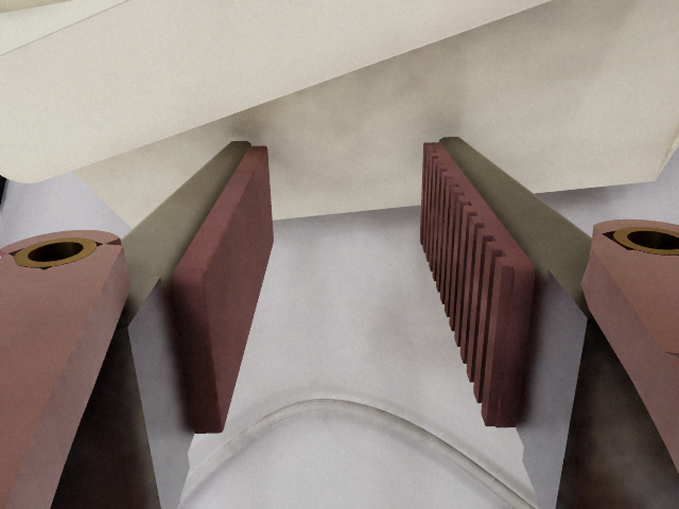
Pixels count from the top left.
Q: How far back from the surface at column 40, row 72 is the off-white cable near column 343, row 407 along the optical axis?
A: around 7.3 centimetres
Q: Can you tell how far the surface at column 246, row 303 is from the camera?
A: around 8.0 centimetres
Q: How far away does the surface at column 145, row 308 sit from the point where this was shot?
A: around 4.8 centimetres
Q: distance from camera to the surface at column 306, row 141?
A: around 10.9 centimetres
